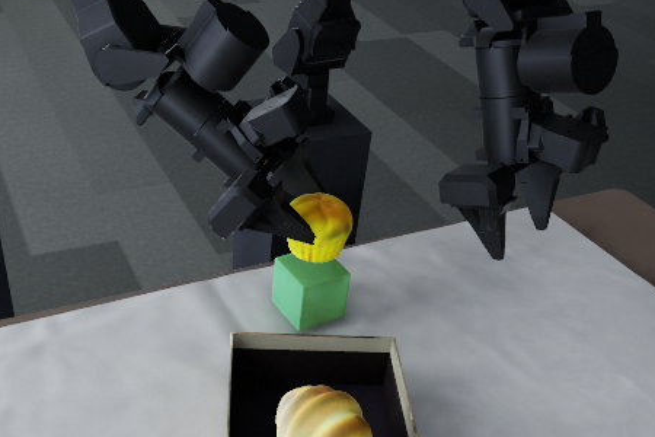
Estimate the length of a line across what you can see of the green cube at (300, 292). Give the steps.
Real size ≈ 8.2 cm
Endpoints: (272, 288), (346, 299)
Size in pixels = √((346 - 272)² + (299 - 288)²) = 75 px
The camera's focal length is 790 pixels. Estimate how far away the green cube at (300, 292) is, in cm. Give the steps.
Distance = focal length × real size / size in pixels = 790 × 8.2 / 75 = 86.4 cm
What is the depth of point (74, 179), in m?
2.533
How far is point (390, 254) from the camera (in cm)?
97.1
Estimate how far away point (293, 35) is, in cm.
99.0
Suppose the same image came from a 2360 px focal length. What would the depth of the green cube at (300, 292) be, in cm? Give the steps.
Distance = focal length × real size / size in pixels = 2360 × 8.2 / 75 = 258.0 cm
